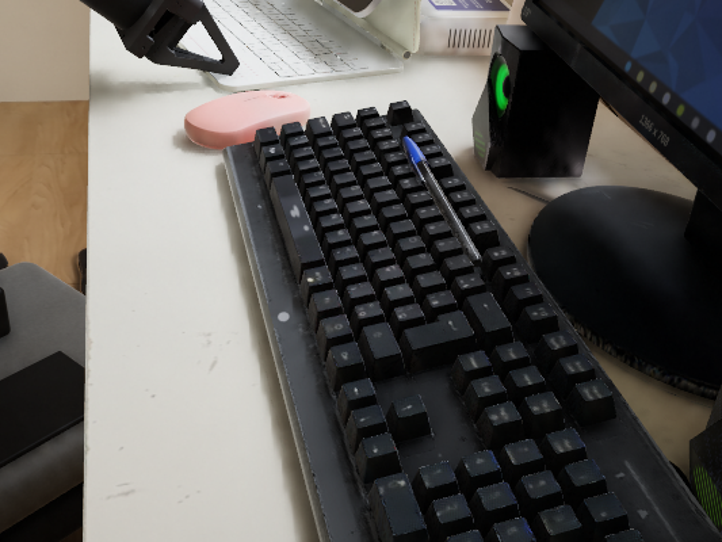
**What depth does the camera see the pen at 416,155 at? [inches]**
23.8 inches

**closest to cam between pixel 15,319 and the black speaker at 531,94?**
The black speaker at 531,94

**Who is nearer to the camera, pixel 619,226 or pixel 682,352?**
Pixel 682,352

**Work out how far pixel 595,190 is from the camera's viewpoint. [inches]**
26.5 inches

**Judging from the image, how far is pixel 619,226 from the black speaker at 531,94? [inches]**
4.8 inches

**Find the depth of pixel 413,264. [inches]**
20.2 inches

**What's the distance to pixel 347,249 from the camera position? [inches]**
21.0 inches

